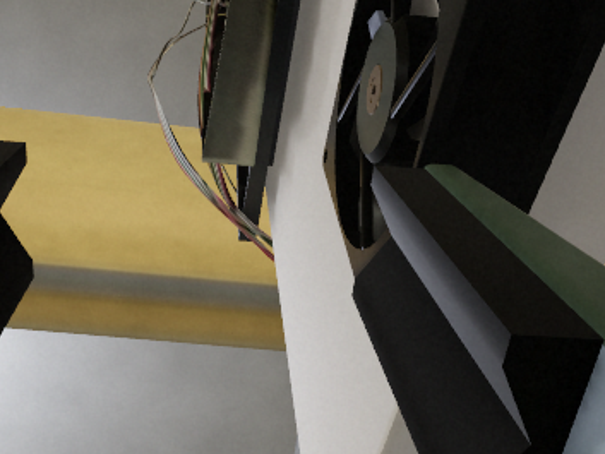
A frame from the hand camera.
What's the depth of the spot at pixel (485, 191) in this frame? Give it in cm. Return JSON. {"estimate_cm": 8.9}
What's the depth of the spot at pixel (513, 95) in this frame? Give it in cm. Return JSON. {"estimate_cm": 12.6}
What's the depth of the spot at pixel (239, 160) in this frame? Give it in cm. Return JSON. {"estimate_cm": 42.2}
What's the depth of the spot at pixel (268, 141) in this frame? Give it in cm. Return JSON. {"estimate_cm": 47.2}
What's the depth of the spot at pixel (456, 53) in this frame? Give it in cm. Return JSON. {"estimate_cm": 11.8}
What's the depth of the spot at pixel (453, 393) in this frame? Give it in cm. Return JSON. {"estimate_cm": 7.0}
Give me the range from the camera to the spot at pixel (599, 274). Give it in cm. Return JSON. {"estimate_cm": 6.6}
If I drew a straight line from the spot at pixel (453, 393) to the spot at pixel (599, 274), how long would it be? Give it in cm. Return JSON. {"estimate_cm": 1.8}
